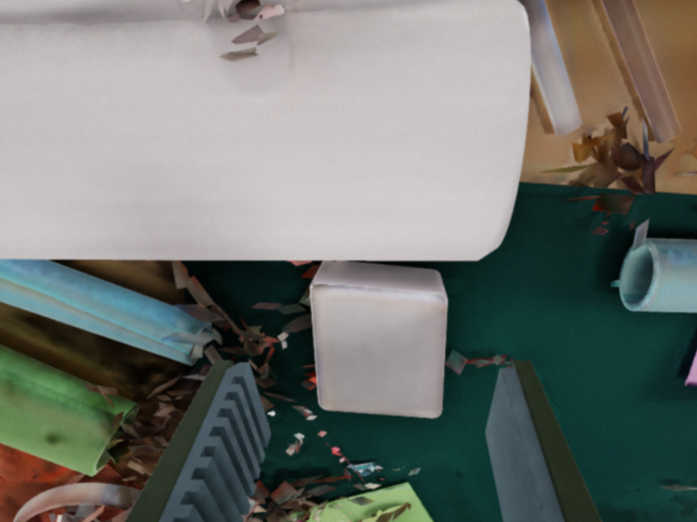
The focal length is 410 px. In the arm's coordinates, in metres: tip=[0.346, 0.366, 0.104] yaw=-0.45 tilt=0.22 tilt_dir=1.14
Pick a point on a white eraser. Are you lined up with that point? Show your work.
White eraser: pixel (381, 319)
Where the gripper would land: (378, 341)
Error right in the picture ≈ 0.001 m
Error up in the picture ≈ 0.007 m
Picture right, in the arm's axes = (cos(yaw), sin(yaw)) = (cos(-0.45), sin(-0.45)) = (0.900, -0.435)
Picture up, in the arm's axes = (-sin(yaw), cos(yaw)) = (0.435, 0.900)
Move = error right × picture right + error up × picture up = 0.001 × (0.900, -0.435) + 0.007 × (0.435, 0.900) = (0.004, 0.006) m
Target = tip + move = (0.346, 0.366) + (0.004, 0.006) = (0.350, 0.372) m
Distance to move = √(0.004² + 0.006²) = 0.007 m
Lined up (within 0.02 m)? 0.007 < 0.02, so yes
